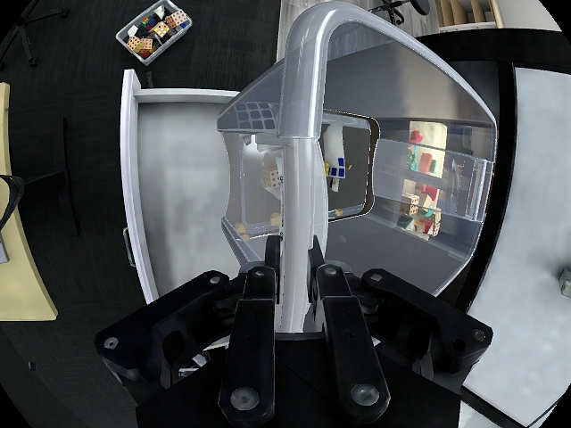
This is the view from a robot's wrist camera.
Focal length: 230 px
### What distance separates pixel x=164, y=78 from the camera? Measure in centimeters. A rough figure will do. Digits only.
92

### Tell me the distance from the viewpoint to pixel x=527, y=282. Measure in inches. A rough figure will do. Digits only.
4

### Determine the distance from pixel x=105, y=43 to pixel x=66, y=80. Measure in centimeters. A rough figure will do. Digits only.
28

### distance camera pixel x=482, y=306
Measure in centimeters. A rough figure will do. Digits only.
15

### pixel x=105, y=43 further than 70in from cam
no

